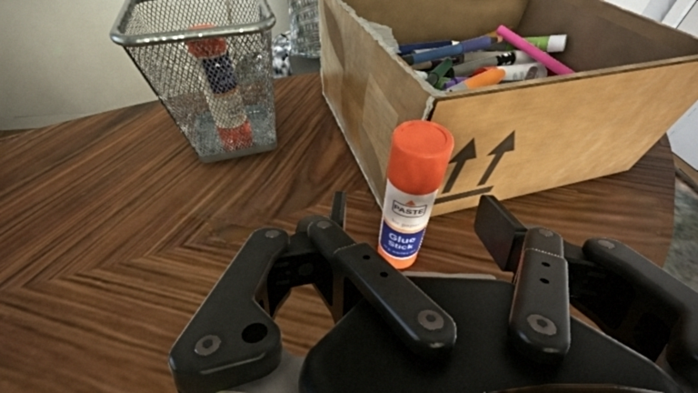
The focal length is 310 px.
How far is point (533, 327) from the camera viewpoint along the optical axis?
0.068m

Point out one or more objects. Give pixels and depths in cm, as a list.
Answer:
- pen (560, 69): 28.9 cm
- glue stick (407, 209): 15.7 cm
- marker (540, 43): 30.1 cm

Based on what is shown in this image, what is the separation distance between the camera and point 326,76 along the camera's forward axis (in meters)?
0.313

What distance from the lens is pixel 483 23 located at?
336 millimetres

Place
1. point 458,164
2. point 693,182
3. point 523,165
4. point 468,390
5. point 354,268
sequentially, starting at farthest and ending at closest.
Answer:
point 693,182 > point 523,165 > point 458,164 > point 354,268 > point 468,390

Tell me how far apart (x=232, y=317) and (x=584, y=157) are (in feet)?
0.872

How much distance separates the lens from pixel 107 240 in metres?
0.215

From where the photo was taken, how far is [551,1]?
1.007 ft

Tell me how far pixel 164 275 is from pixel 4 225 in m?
0.139

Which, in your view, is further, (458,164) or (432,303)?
(458,164)

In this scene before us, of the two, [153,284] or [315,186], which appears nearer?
[153,284]

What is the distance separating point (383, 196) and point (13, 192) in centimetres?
29.5

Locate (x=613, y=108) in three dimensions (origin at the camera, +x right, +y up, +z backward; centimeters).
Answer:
(16.8, 5.6, -19.4)

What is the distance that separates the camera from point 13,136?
0.293m

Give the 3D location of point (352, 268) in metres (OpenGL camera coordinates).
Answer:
(0.001, -0.021, -0.088)

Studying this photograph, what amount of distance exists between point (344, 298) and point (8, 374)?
0.195m

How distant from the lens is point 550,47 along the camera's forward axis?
0.975 feet

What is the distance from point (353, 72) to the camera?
23.2 centimetres
